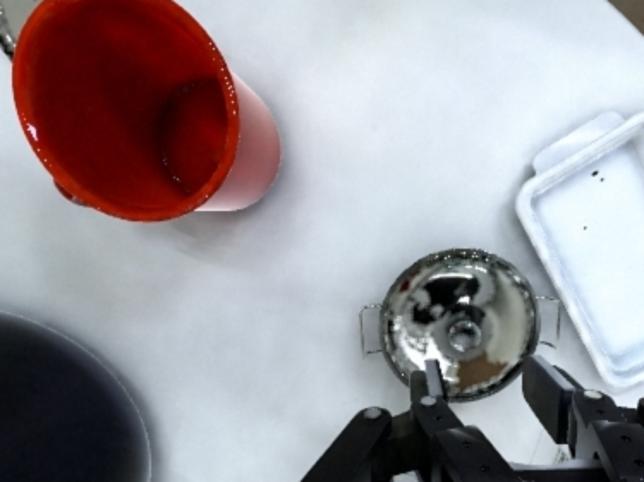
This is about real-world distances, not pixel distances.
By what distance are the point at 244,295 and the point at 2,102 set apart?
183mm

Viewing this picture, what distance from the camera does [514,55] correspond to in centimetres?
21.7

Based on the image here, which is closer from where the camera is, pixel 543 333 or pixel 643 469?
pixel 643 469

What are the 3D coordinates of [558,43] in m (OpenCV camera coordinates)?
(0.147, -0.117, 0.210)

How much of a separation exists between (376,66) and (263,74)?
0.228 feet

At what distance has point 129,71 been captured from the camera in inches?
9.04

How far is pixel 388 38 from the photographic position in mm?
234

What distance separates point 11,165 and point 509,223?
32.5 cm

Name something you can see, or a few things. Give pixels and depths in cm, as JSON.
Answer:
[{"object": "lid", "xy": [473, 299], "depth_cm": 18.8}, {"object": "white rectangular kitchenware", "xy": [617, 191], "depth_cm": 20.2}, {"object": "red mug", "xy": [136, 52], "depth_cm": 22.1}]

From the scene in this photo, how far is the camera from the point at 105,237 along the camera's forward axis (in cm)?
28.4

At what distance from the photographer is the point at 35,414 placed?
0.223m

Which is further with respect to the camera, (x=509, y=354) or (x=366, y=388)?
(x=366, y=388)

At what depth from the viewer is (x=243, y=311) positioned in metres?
0.267

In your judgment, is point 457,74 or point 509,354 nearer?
point 509,354

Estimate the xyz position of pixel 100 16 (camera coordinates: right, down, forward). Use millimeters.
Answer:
(-84, -88, 193)

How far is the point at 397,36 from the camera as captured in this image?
0.232m

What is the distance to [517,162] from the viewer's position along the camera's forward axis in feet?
0.716

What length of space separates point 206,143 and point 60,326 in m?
0.171
